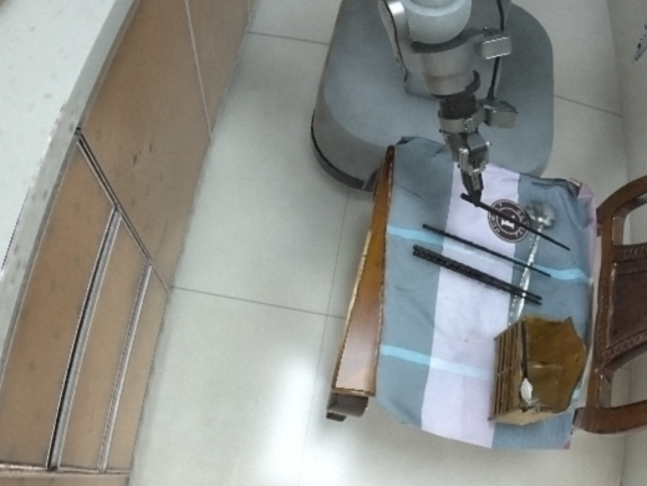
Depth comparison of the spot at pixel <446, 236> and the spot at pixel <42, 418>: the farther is the spot at pixel <446, 236>.
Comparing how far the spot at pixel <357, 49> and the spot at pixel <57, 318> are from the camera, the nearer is the spot at pixel <57, 318>.
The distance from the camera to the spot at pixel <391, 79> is 131 cm.
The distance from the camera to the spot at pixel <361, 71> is 131 cm.
